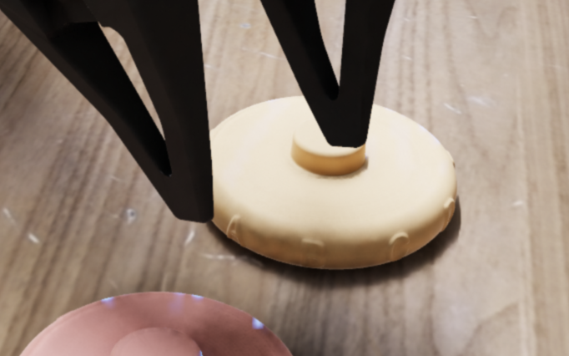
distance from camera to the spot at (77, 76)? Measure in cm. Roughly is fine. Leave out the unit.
34
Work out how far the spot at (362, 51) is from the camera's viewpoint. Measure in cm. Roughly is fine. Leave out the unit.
36
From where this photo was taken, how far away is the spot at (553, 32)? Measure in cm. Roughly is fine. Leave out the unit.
58
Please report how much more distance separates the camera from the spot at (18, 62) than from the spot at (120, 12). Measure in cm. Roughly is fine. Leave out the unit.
23
